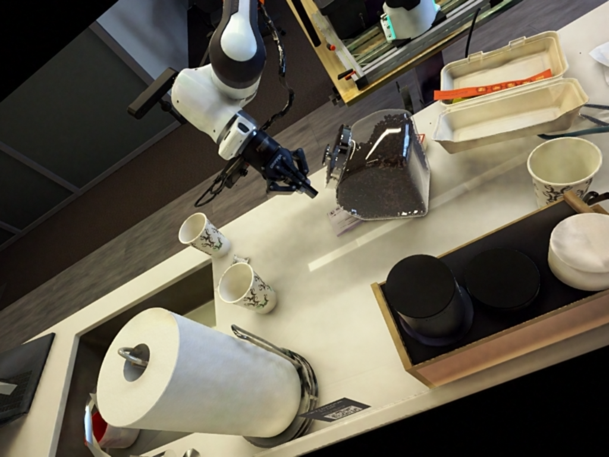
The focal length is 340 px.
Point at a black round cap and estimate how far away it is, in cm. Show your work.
Pixel: (507, 268)
Opposite edges: (502, 248), (502, 312)
Apparent span = 312 - 248 = 64 px
True span ≈ 7.3 cm
Distance = focal length × true span / apparent span = 340 × 7.3 / 64 = 38.8 cm
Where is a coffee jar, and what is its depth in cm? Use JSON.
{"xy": [389, 166], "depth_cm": 57.6}
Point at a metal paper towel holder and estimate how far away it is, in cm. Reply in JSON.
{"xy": [270, 443], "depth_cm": 58.0}
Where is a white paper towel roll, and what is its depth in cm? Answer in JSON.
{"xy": [184, 353], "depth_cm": 39.7}
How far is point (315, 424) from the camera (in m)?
0.596
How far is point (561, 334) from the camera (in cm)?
42.5
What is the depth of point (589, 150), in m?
0.502
